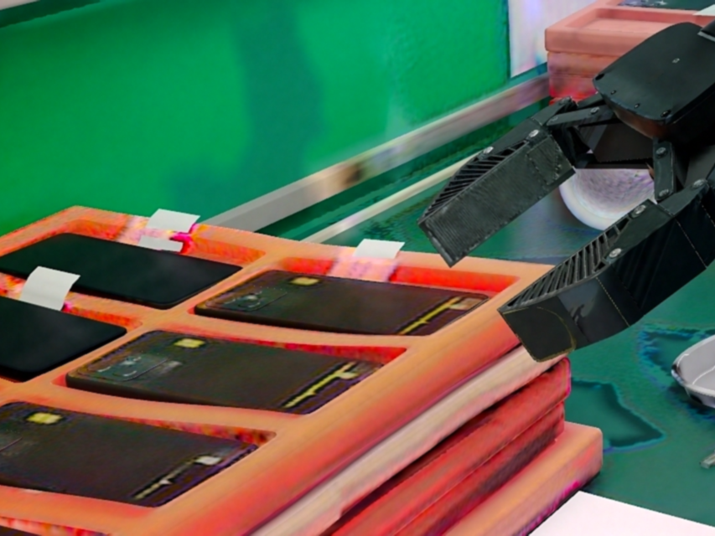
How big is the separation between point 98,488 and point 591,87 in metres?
0.962

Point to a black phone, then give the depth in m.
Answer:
[12,345], 0.886 m

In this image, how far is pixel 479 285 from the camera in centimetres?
90.1

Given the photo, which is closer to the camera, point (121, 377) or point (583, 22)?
point (121, 377)

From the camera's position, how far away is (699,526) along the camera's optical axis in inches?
33.91

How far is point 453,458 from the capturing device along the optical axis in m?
0.808

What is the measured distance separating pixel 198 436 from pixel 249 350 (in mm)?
107

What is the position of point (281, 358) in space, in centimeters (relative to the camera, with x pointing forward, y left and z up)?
(82.7, 3.9, -4.7)

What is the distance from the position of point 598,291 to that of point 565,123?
5.22 inches

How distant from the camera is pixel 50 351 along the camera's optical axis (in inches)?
34.43

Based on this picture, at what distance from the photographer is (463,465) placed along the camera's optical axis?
2.688 ft

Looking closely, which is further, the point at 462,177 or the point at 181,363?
the point at 181,363

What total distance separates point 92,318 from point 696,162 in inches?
17.14

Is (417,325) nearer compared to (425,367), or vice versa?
(425,367)

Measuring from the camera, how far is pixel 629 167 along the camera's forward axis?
2.238ft

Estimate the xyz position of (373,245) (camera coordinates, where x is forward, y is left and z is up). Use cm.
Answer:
(96.3, -1.0, 1.3)

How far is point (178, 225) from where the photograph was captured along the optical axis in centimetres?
104.8

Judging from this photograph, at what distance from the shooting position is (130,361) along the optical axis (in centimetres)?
84.4
